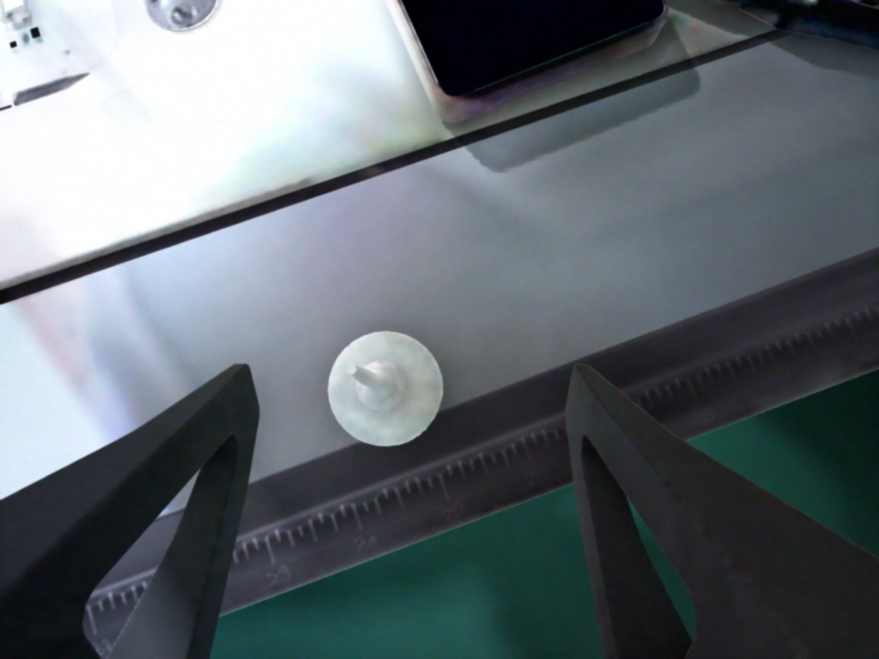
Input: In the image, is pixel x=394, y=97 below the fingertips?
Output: no
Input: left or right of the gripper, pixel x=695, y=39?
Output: right
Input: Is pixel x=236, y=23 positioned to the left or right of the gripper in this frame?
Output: left
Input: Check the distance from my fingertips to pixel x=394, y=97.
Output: 10.3 centimeters
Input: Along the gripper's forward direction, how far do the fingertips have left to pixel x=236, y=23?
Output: 11.5 centimeters
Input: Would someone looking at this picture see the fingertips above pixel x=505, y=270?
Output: no
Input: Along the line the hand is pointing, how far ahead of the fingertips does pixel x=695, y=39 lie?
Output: 11.2 centimeters
